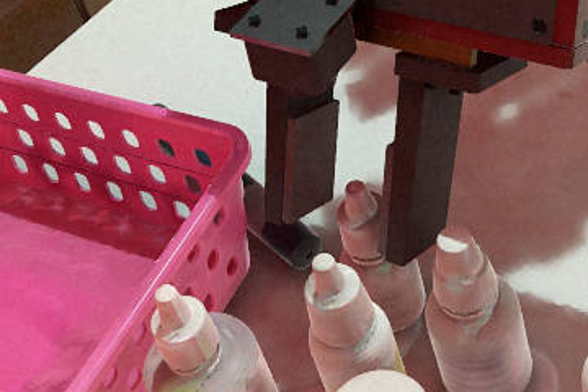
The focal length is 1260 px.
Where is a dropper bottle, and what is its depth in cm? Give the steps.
Location: (459, 343)
Edge pixels: (436, 354), (525, 333)
Apparent size = √((525 − 436)² + (354 − 333)²) = 91 px
Actual size ≈ 2.9 cm
Distance from the camera = focal length × actual size / apparent size = 1260 × 2.9 / 91 = 40.2 cm
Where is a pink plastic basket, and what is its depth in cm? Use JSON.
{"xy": [56, 335], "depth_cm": 46.9}
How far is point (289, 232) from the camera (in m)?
0.463
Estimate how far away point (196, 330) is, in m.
0.357
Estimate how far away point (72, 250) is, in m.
0.499
